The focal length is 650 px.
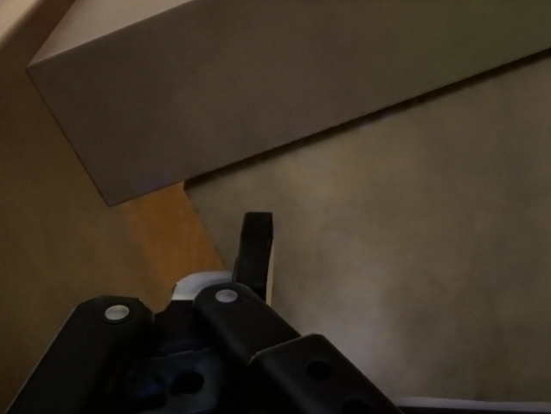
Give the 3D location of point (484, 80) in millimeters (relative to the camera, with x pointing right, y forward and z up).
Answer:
(60, 188, 36)

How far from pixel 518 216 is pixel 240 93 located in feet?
0.33

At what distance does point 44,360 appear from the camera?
98 mm

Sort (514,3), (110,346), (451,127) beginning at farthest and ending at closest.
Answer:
(451,127), (514,3), (110,346)

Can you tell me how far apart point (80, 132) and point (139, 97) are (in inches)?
0.80

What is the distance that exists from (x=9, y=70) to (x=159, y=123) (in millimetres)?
40

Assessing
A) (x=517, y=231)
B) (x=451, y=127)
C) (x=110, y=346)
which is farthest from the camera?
(x=517, y=231)

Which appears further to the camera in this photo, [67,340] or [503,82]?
[503,82]

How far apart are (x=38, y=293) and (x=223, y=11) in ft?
0.27

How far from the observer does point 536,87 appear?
0.19 m

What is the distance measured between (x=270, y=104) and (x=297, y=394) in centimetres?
10.9

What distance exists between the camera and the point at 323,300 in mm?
227

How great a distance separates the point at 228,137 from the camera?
186mm

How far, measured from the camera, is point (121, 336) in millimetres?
105

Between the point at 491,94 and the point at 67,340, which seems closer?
the point at 67,340

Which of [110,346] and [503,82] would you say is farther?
[503,82]

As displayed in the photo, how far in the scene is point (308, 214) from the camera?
208mm

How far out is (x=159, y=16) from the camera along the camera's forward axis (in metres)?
0.17

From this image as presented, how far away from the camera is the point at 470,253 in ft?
0.72

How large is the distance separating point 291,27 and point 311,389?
110mm

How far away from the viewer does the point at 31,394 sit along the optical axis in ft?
0.30

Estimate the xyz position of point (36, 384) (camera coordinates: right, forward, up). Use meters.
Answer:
(-0.034, 0.093, -0.025)

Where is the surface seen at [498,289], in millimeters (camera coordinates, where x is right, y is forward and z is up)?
(78, 230, -29)
